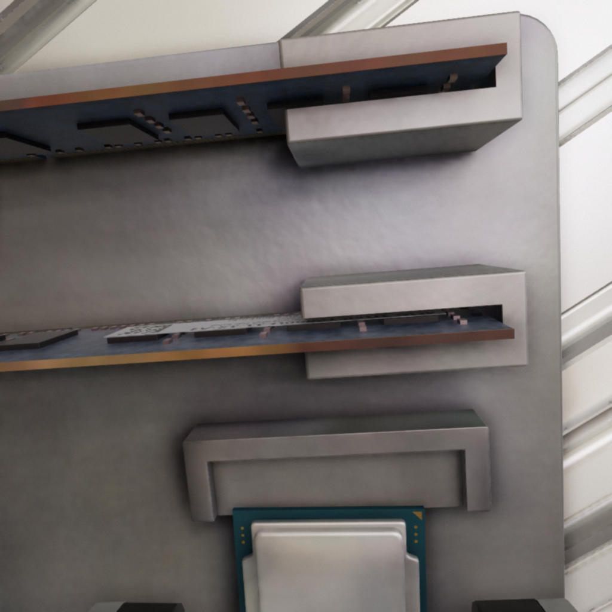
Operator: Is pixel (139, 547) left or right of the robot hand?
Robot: Left
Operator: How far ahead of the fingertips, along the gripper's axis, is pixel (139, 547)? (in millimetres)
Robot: 19 mm
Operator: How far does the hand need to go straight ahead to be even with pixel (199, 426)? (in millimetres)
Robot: 11 mm
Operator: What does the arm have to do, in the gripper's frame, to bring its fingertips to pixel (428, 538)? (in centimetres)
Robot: Right 2.1 cm, up 1.0 cm, forward 1.8 cm
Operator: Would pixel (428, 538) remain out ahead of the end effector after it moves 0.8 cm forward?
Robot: Yes
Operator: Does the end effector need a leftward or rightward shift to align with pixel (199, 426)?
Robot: Left
